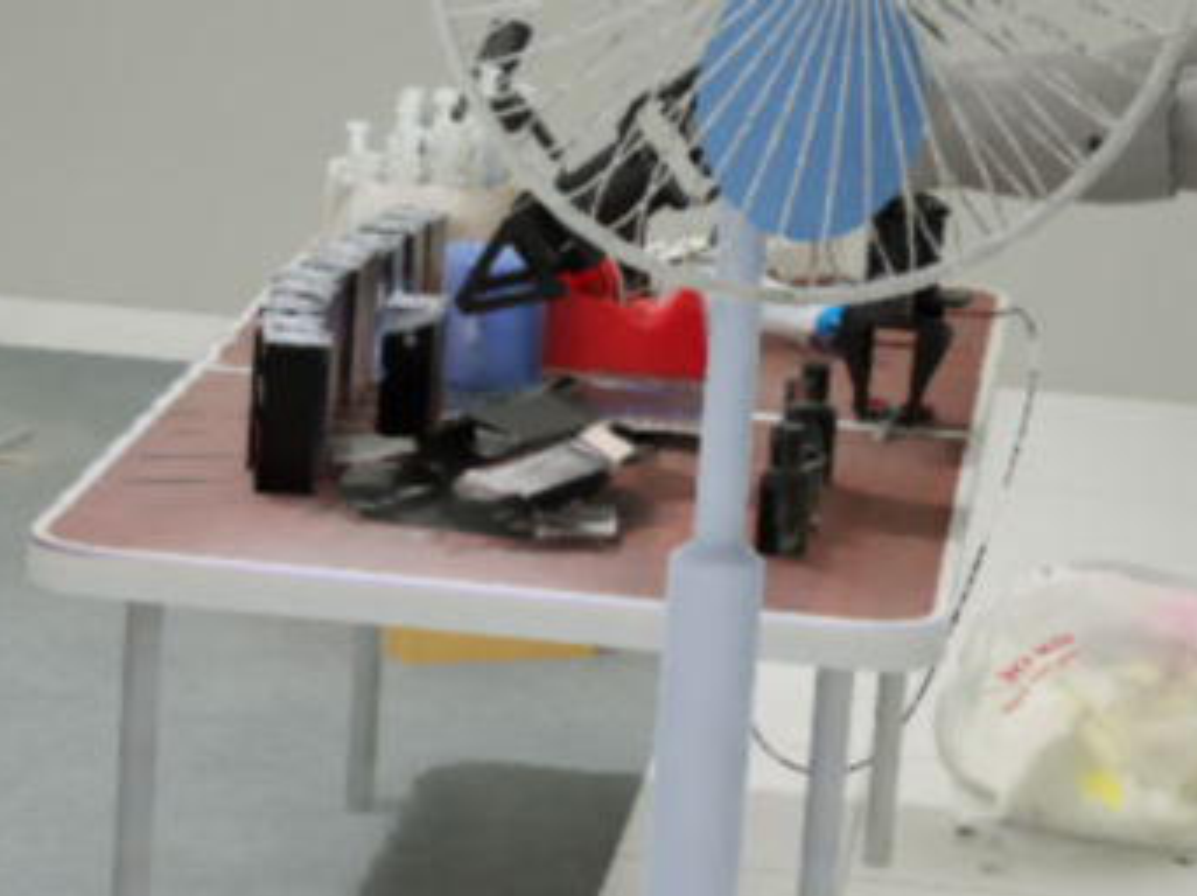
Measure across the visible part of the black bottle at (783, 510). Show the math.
Actual span ≈ 5.8 cm
Endpoints: (780, 555), (787, 469)
Span in the image = √((787 - 780)² + (555 - 469)²) = 86 px
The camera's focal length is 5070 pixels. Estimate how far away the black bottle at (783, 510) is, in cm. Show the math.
Distance from the camera = focal length · actual span / span in the image = 5070 · 5.8 / 86 = 341.9 cm
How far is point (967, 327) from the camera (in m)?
4.17
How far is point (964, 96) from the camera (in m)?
3.42
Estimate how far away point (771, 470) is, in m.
3.34
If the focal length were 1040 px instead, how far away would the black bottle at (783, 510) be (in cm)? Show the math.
Distance from the camera = focal length · actual span / span in the image = 1040 · 5.8 / 86 = 70.1 cm
